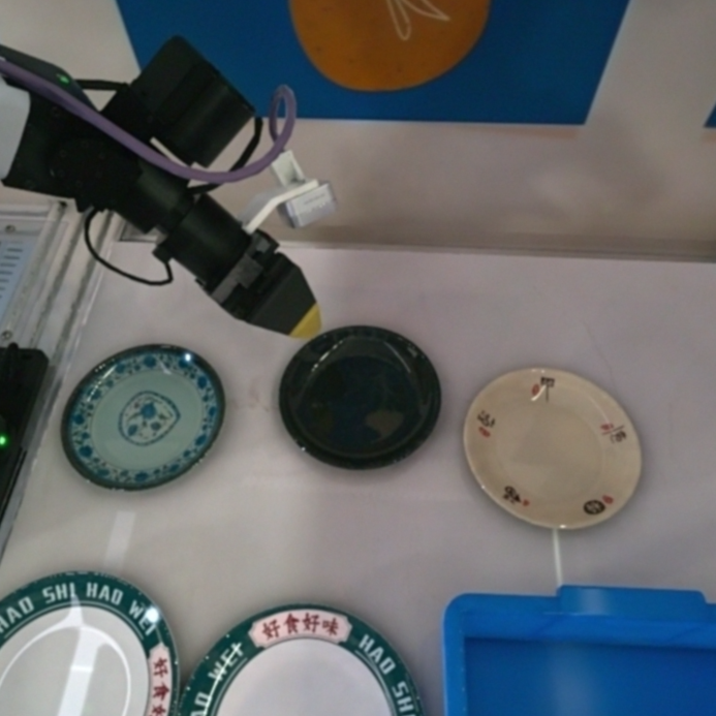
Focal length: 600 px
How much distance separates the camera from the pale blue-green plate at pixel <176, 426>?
About 55.8 cm.
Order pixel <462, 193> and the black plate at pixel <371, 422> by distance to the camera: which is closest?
The black plate at pixel <371, 422>.
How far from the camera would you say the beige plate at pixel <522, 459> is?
About 53.8 cm.
